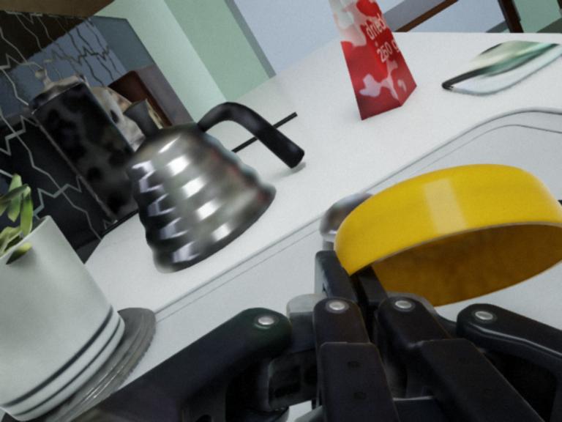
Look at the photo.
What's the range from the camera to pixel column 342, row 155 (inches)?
approx. 20.4 in
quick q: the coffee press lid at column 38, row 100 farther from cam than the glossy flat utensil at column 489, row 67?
yes
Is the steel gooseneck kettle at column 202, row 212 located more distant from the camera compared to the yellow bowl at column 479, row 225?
yes
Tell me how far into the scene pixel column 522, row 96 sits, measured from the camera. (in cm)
approx. 39.9 cm
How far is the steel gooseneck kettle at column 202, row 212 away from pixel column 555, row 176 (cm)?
approx. 30.5 cm
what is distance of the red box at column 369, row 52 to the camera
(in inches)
approx. 20.7 in
